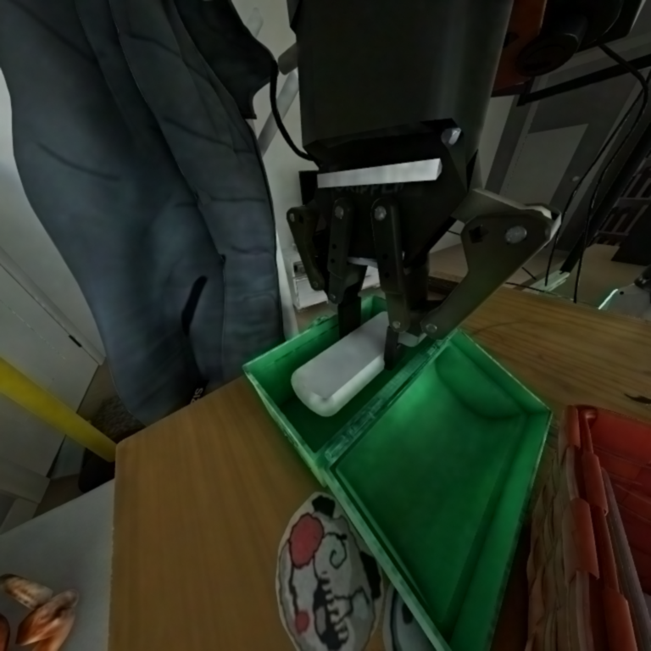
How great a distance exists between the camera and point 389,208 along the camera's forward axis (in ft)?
0.28

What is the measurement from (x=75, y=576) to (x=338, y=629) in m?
0.79

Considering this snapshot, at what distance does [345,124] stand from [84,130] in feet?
0.99

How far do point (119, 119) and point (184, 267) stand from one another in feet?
0.48

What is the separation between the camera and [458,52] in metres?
0.06

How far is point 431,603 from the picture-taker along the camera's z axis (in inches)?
3.36

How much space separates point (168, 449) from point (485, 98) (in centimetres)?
25.8

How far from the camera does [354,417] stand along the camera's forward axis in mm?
103

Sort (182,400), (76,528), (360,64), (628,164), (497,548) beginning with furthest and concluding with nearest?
(628,164)
(76,528)
(182,400)
(497,548)
(360,64)

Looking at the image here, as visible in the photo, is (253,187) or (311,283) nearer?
(311,283)

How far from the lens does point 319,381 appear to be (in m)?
0.13

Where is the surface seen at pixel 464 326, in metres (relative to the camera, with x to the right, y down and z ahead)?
(0.172, 0.002, 0.253)

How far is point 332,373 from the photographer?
13.1 centimetres

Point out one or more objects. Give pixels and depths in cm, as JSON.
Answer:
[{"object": "white rounded box", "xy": [356, 364], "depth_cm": 13.6}]

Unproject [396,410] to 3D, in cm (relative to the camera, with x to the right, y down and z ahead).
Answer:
(4.9, 5.9, 14.2)

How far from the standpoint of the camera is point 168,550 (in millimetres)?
111

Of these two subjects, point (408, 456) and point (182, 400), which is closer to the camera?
point (408, 456)

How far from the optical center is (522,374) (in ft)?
0.62
